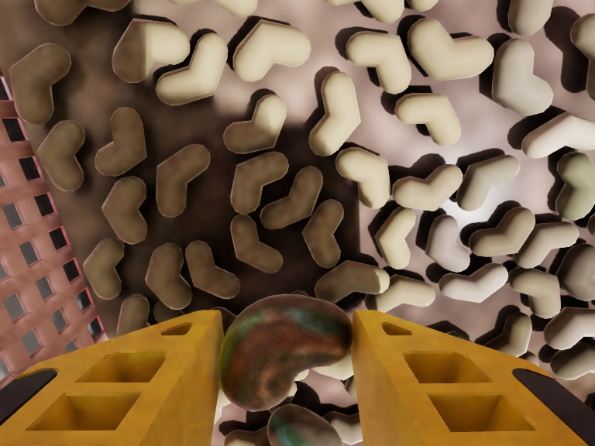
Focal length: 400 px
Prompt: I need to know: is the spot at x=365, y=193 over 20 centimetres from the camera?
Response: No

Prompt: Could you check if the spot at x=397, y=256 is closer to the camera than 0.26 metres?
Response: Yes

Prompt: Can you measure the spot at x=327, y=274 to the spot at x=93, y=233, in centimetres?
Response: 6 centimetres

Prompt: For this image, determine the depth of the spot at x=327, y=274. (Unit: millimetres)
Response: 108 millimetres

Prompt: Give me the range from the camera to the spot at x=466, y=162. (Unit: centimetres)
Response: 10 centimetres

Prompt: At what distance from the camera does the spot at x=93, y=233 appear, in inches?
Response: 4 inches

